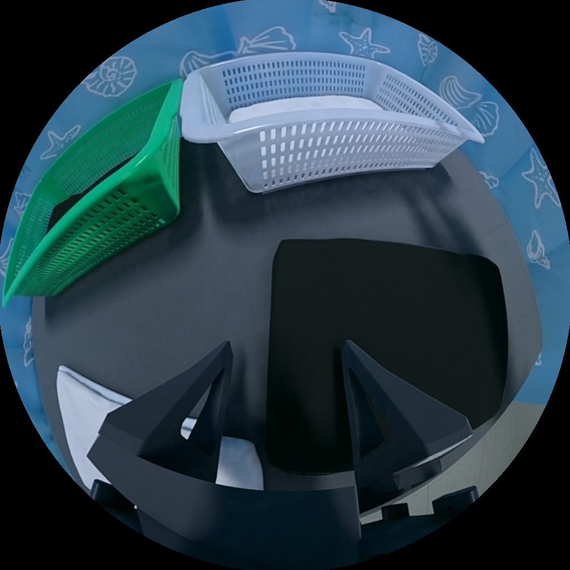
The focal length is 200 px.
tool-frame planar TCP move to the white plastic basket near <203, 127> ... 5 cm left and 13 cm up.
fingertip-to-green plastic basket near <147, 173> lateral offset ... 10 cm left.
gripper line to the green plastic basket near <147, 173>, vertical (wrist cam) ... 10 cm up.
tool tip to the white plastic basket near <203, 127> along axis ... 5 cm.
